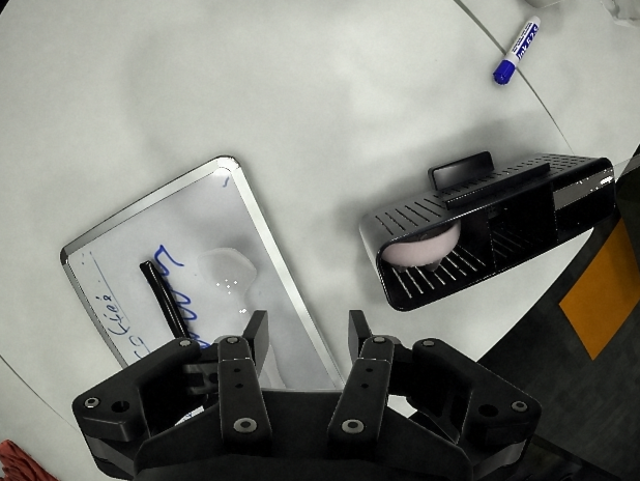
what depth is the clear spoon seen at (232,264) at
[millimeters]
328 mm.
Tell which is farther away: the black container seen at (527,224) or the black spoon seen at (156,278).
The black spoon.
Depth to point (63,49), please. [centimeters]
28.1 cm.
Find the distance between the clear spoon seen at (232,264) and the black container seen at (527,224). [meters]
0.306 m.
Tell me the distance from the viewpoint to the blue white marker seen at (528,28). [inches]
10.9 in.
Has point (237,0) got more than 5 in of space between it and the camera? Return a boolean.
True
